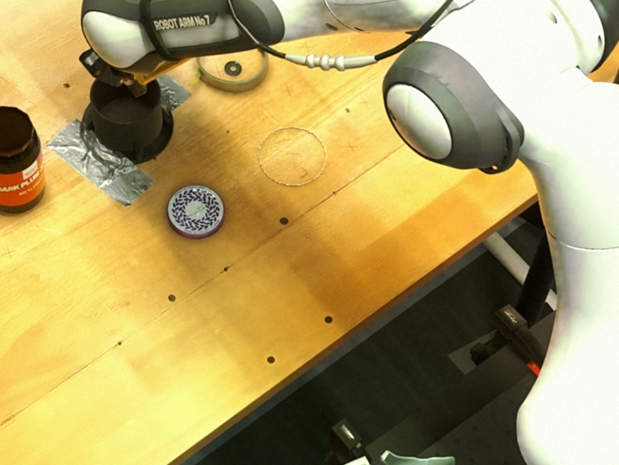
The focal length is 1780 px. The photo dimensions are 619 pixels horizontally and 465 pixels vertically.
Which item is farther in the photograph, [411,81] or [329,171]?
[329,171]

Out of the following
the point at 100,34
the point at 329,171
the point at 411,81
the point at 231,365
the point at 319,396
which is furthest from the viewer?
the point at 319,396

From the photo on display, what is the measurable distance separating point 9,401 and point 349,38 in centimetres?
60.8

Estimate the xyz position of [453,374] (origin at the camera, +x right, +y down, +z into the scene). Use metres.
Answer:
(0.233, 0.229, 2.885)

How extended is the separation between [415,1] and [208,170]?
0.681 m

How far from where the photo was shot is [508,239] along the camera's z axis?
301.1 cm

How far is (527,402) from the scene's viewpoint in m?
1.504

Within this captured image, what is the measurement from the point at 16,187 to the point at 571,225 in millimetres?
760

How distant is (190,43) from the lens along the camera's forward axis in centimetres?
156.8

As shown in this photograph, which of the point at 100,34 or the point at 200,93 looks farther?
the point at 200,93

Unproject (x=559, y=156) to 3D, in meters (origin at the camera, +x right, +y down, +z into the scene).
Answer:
(0.192, -0.058, 1.366)

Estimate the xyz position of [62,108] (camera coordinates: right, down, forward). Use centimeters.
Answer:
(-28.8, -14.4, 206.9)

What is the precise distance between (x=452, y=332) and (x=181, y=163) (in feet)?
3.237

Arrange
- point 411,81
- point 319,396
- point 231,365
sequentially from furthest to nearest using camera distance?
point 319,396, point 231,365, point 411,81

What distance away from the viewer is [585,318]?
144.3cm

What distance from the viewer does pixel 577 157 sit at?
4.450ft

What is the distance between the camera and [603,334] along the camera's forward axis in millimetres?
1441

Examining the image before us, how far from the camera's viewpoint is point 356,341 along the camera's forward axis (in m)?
2.901

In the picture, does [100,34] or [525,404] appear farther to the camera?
[100,34]

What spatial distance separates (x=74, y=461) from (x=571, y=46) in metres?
0.758

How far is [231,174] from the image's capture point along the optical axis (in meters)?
2.041

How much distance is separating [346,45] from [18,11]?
39.5 cm

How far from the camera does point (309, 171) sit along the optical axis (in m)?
2.050
